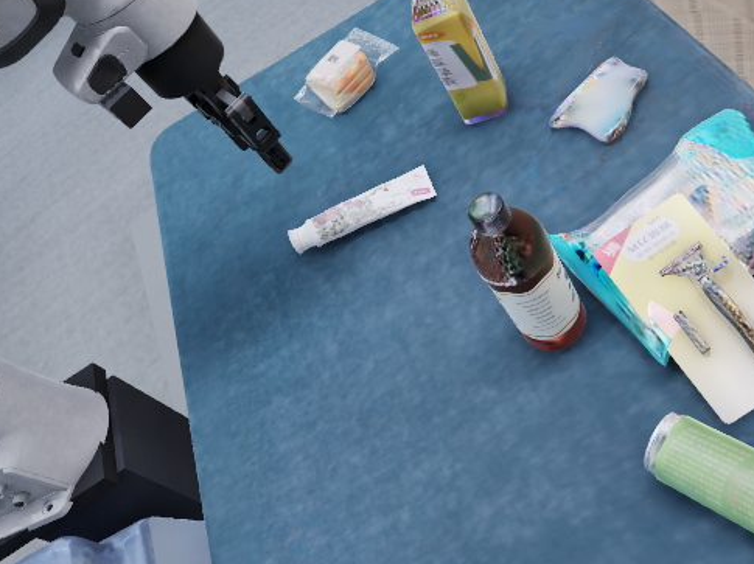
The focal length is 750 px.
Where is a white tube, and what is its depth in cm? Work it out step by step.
Position in the image: (336, 218)
Endpoints: (291, 240), (429, 180)
Size in the image = √((429 − 291)² + (240 − 180)²) = 150 px
True size ≈ 17.8 cm
Depth = focal length × true size / size in the image = 750 × 17.8 / 150 = 89.0 cm
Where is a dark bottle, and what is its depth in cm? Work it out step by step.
Position in the image: (555, 322)
Endpoints: (497, 299), (561, 264)
Size in the image = √((561 − 497)² + (299 − 264)²) = 73 px
True size ≈ 6.2 cm
Depth = focal length × true size / size in the image = 750 × 6.2 / 73 = 63.7 cm
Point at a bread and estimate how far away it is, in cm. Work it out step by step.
Position in the image: (336, 76)
Endpoints: (312, 110), (376, 37)
Size in the image = √((376 − 312)² + (110 − 37)²) = 97 px
True size ≈ 13.8 cm
Depth = focal length × true size / size in the image = 750 × 13.8 / 97 = 106.7 cm
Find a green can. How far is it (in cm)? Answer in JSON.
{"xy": [678, 454], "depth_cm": 55.7}
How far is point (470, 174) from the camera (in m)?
0.877
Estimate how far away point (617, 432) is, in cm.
64.1
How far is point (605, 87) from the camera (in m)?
0.842
